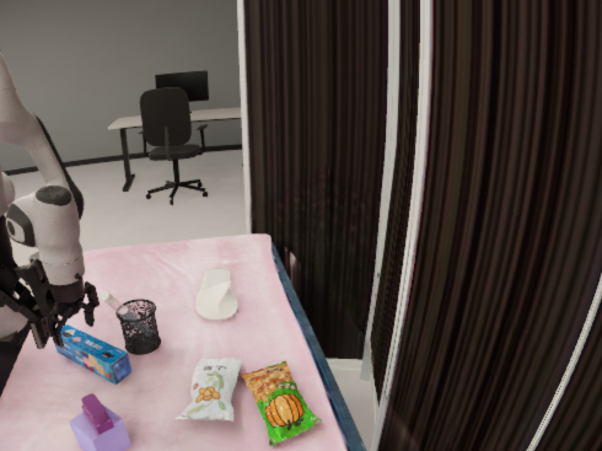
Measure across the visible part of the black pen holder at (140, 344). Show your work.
Actual size ≈ 8.0 cm
Edge pixels: (121, 329), (157, 324)
Size in pixels = √((157 − 121)² + (329 − 324)²) = 36 px
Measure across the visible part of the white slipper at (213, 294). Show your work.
Actual size ≈ 9.8 cm
Edge pixels: (198, 294), (234, 294)
Size in pixels = 234 − 198 = 36 px
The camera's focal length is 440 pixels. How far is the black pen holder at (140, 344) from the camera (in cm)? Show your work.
Depth = focal length × actual size / size in pixels = 440 × 8.0 / 36 = 97.8 cm
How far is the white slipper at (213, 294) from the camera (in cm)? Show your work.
Depth = focal length × actual size / size in pixels = 440 × 9.8 / 36 = 119.8 cm
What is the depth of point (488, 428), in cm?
80.2
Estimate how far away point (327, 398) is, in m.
0.796
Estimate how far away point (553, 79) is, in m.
0.535
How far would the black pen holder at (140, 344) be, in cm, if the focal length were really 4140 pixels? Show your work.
Depth = focal length × actual size / size in pixels = 4140 × 8.0 / 36 = 920.0 cm
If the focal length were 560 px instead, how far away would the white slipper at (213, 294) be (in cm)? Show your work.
Depth = focal length × actual size / size in pixels = 560 × 9.8 / 36 = 152.4 cm
